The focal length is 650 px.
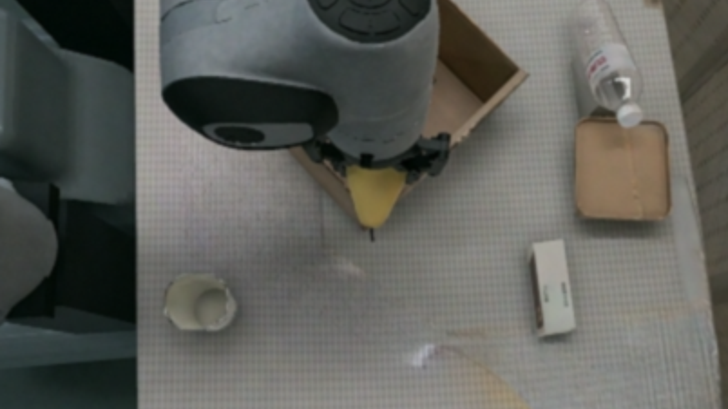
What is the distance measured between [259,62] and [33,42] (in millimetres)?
724

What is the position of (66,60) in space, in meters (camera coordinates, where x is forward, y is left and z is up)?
(1.080, 0.470, 0.226)

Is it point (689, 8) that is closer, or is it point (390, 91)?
point (390, 91)

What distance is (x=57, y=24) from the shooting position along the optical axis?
1140 mm

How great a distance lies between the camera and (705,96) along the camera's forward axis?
1.351m

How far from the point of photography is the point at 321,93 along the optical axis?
40.2cm

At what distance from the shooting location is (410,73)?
15.51 inches

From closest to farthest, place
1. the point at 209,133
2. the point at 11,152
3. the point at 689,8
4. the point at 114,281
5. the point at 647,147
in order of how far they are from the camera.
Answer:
the point at 209,133
the point at 647,147
the point at 11,152
the point at 114,281
the point at 689,8

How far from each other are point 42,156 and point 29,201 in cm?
13.5

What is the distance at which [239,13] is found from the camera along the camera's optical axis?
387mm

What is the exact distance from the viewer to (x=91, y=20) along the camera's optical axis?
113.3 cm

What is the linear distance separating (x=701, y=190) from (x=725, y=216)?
0.485ft

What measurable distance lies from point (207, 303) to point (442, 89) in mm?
418

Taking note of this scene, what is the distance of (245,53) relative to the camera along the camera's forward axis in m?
0.385

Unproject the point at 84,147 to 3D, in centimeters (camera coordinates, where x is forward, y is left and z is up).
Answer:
(106.2, 43.9, 8.8)

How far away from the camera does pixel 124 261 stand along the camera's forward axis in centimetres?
104.2

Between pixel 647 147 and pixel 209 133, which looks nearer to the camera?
pixel 209 133
